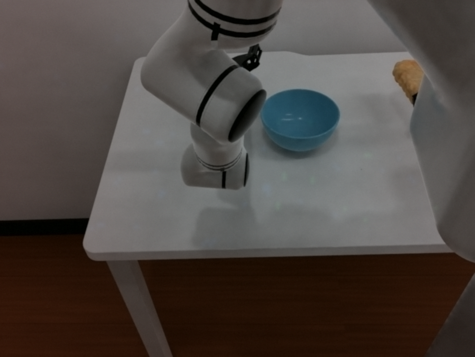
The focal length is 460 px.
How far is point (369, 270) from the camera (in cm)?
155.2
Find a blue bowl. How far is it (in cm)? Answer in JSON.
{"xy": [307, 122], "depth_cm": 93.6}
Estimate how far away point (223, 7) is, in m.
0.307
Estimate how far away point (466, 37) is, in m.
0.271
